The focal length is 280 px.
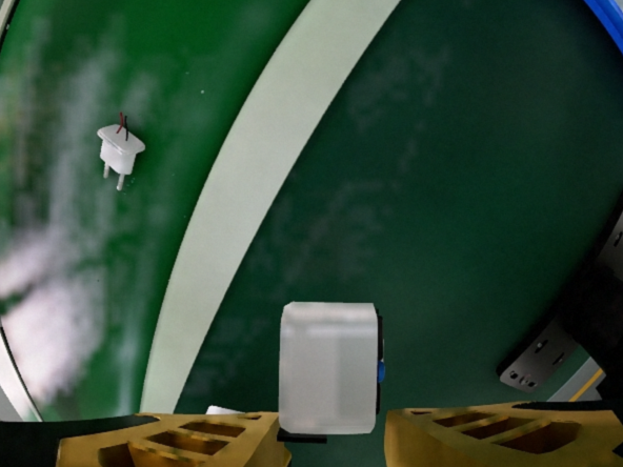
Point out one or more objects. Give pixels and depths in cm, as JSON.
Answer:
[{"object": "white adapter plug", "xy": [122, 158], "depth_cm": 14.8}, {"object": "white block", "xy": [338, 392], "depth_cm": 5.1}]

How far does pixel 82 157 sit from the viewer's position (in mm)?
169

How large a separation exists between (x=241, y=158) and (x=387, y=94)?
87 mm

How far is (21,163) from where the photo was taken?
17.8 cm

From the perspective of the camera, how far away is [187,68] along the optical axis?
14.3 cm

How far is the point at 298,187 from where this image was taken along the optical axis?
153 millimetres

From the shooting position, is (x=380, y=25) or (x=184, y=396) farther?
(x=184, y=396)

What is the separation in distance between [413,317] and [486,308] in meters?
0.06

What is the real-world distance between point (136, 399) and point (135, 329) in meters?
0.14

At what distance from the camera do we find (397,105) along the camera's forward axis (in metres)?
0.13

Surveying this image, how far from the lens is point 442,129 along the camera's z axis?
13.4 centimetres

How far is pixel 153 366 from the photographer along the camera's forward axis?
0.713 ft

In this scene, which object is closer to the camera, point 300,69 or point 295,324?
point 295,324

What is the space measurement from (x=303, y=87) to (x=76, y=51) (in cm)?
20.9

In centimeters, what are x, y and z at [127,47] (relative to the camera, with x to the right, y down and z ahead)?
(-13.2, -13.4, 13.9)

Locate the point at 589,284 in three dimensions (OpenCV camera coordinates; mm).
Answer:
(205, 36, 130)

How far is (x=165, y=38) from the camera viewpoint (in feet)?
0.45

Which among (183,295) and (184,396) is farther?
(184,396)
